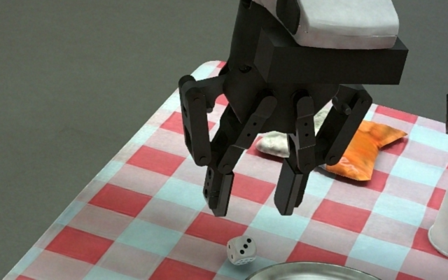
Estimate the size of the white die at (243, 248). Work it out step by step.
Actual size: about 2.3 cm
Endpoints: (227, 253), (256, 246)
Size in pixels = sqrt((256 - 227)^2 + (253 - 246)^2) = 30 px
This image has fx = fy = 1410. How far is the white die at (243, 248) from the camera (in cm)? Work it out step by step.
Distance = focal length * actual size / size in pixels = 1410 * 2.3 / 30 = 108.1 cm
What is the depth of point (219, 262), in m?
1.060
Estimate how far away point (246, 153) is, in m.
1.229
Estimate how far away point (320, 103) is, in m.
0.964
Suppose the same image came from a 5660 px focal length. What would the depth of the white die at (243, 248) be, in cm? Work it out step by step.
Distance = focal length * actual size / size in pixels = 5660 * 2.3 / 30 = 433.9 cm
